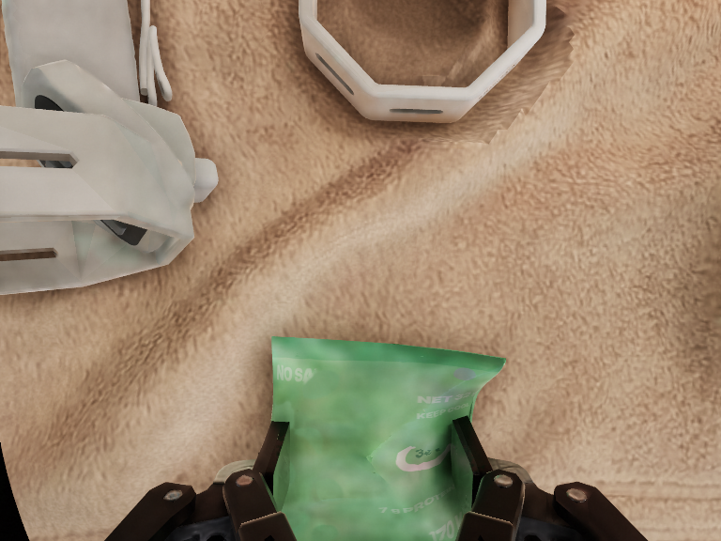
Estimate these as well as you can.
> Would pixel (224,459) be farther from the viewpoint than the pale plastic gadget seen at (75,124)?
yep
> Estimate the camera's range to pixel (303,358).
It's about 16.9 centimetres away.
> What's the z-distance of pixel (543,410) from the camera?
19.9 centimetres.
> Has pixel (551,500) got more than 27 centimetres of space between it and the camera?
nope
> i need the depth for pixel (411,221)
The depth is 18.8 centimetres.
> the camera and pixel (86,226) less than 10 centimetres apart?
nope
